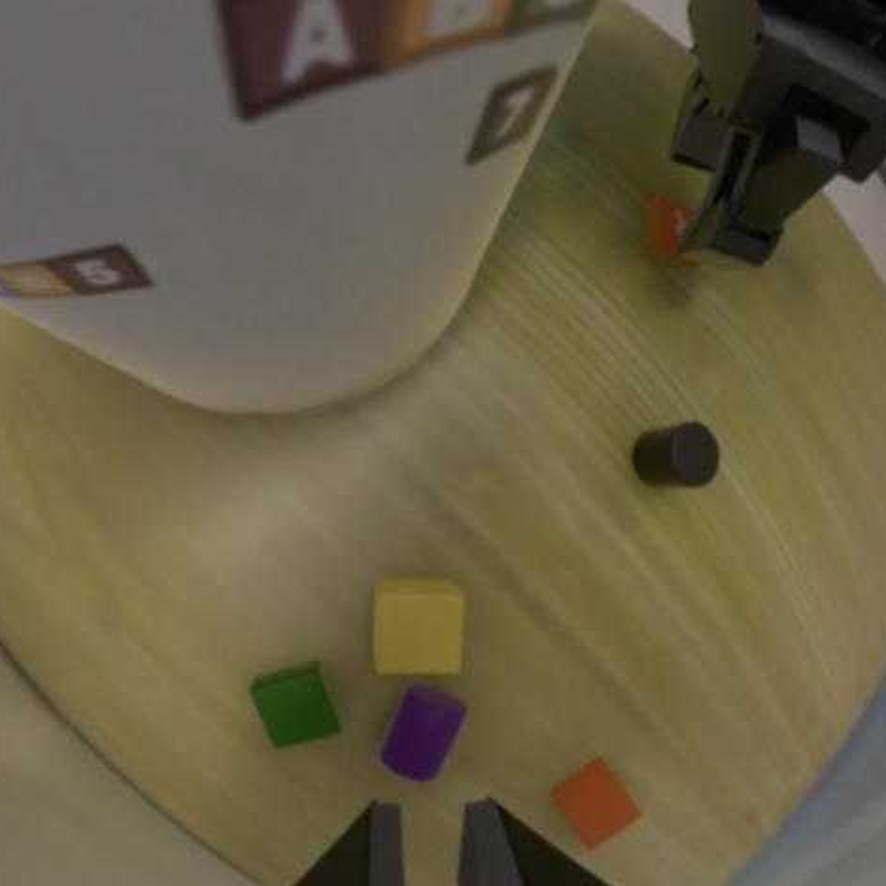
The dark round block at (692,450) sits 172 mm from the gripper's fingertips.
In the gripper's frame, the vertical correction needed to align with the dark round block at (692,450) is 94 mm up.
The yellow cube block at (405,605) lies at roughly 171 mm from the camera.
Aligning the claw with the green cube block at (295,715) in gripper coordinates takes 46 mm left and 14 mm down.
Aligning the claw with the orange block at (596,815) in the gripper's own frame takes 93 mm right and 79 mm down.
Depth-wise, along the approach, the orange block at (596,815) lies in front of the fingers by 96 mm.
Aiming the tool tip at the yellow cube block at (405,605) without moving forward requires 3 mm left and 36 mm up.
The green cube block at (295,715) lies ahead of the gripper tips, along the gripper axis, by 96 mm.
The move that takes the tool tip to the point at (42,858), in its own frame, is 134 mm left, 52 mm down and 22 mm forward.
